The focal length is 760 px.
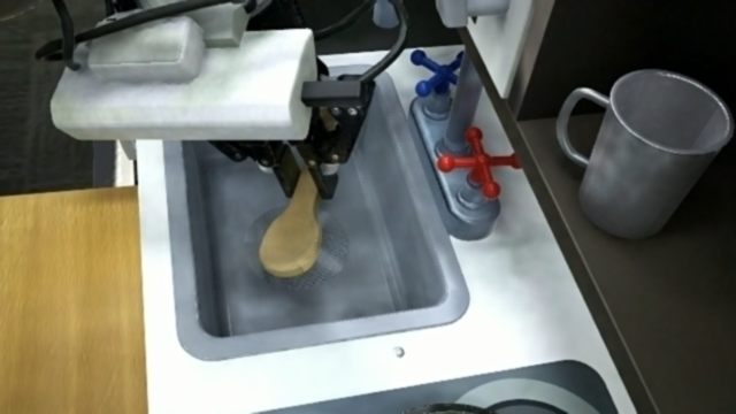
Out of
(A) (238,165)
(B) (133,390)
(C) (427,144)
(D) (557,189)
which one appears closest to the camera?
(D) (557,189)

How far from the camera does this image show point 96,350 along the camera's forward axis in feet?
3.309

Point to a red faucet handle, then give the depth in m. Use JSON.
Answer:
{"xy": [484, 174], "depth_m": 0.489}

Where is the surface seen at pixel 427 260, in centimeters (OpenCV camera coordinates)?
(4.1, 3.7, 52.9)

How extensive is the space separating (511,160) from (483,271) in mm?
77

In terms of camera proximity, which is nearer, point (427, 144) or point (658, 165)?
point (658, 165)

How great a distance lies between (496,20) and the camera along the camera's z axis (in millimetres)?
309

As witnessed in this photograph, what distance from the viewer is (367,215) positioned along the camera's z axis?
625 mm

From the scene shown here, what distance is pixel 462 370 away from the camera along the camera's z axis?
1.522 ft

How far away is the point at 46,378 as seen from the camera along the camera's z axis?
97.7 cm

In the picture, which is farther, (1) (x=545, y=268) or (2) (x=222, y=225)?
(2) (x=222, y=225)

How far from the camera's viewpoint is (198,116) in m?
0.351

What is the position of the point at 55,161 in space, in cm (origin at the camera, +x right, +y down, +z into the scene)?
(-68.6, -10.0, 167.6)

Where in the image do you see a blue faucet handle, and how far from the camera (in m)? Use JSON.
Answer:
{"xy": [419, 56], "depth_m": 0.557}

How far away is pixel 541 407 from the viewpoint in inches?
17.80

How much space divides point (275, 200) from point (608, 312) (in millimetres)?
409

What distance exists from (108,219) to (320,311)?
68.8 cm

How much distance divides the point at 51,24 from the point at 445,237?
5.774 feet

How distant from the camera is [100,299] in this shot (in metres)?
1.058

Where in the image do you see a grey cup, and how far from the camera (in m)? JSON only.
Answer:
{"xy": [675, 142], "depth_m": 0.269}

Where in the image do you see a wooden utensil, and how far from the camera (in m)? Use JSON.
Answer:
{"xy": [278, 250], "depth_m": 0.513}
